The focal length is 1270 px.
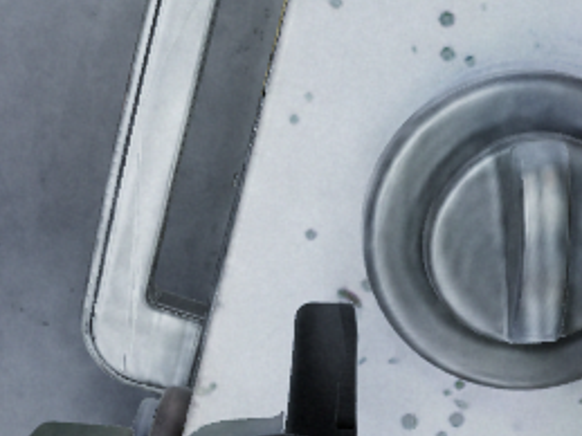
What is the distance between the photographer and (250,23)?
2.511 feet

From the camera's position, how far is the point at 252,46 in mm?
768

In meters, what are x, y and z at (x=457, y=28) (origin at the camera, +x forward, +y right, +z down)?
(0.203, 0.027, -0.030)

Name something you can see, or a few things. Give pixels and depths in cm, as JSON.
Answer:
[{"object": "hob knob", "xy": [542, 194], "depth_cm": 18.8}]

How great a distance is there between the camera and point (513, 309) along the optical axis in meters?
0.194

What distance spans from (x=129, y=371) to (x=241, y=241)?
0.500 ft

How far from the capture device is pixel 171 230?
795 mm

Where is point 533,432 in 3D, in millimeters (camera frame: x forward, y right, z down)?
(219, 42, 37)

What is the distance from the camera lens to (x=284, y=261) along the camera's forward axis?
0.695 ft

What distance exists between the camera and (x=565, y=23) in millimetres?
202

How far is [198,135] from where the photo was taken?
781 mm

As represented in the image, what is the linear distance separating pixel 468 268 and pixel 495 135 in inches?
0.84

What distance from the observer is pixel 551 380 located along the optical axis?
0.694 feet
